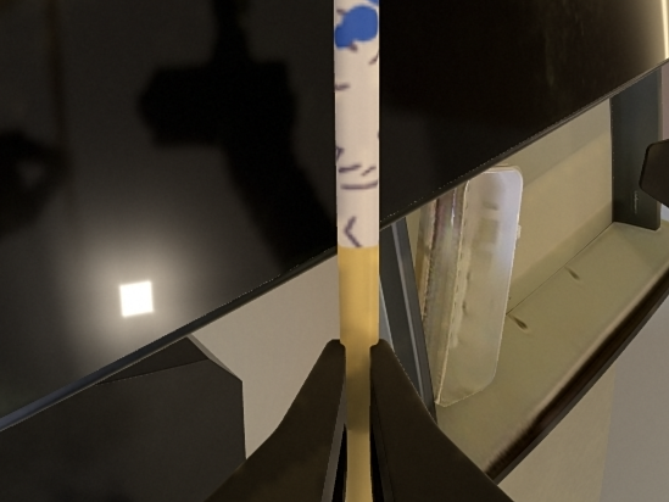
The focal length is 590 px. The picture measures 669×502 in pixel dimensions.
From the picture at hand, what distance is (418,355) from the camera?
0.528m

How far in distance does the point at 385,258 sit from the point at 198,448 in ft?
2.195

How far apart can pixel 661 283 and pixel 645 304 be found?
0.055m

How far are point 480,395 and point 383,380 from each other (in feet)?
1.896

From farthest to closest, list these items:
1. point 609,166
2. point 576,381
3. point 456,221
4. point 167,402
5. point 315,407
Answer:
point 167,402, point 609,166, point 576,381, point 456,221, point 315,407

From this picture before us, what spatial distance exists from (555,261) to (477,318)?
214 mm

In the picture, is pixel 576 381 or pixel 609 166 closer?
pixel 576 381

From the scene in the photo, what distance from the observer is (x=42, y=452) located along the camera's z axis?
81.1 centimetres

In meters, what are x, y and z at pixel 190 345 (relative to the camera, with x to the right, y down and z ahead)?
(-0.249, 0.167, 0.996)

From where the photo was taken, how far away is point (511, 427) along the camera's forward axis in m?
0.576

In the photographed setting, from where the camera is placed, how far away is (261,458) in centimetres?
6.9

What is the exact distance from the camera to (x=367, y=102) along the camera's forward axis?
0.287 feet

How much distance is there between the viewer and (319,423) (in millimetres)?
77

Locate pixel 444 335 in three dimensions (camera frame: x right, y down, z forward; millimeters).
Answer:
(107, 84, 570)

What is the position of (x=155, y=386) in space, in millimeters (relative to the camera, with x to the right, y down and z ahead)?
(-288, 223, 907)

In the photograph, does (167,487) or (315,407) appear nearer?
(315,407)

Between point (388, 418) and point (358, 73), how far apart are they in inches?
1.98

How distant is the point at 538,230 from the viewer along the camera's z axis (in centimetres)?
73.7

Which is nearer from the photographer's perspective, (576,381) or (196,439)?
(576,381)

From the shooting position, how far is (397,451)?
7.0 centimetres

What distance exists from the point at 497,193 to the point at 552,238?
0.214 m

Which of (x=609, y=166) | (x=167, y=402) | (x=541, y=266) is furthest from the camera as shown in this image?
(x=167, y=402)

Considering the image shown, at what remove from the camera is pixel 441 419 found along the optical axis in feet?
2.002
